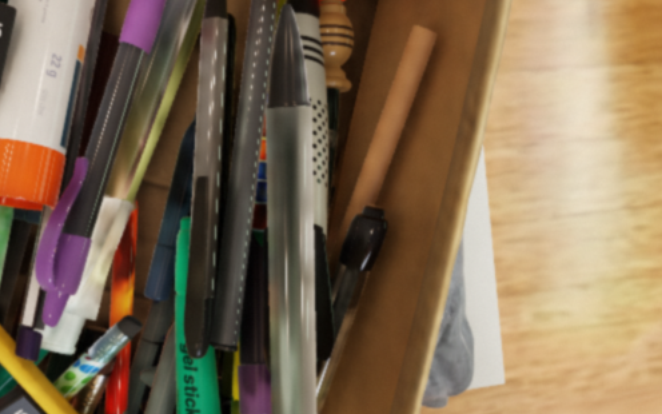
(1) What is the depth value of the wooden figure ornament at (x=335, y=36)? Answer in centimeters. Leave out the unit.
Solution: 24.8
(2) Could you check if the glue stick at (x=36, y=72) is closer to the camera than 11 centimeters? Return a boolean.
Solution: false
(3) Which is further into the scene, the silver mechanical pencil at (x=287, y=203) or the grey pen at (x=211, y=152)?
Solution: grey pen
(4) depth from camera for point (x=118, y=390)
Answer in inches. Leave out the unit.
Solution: 9.9
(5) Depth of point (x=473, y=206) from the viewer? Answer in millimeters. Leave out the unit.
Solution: 937
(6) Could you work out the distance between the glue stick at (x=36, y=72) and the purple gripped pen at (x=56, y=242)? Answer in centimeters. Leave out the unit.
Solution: 5.0
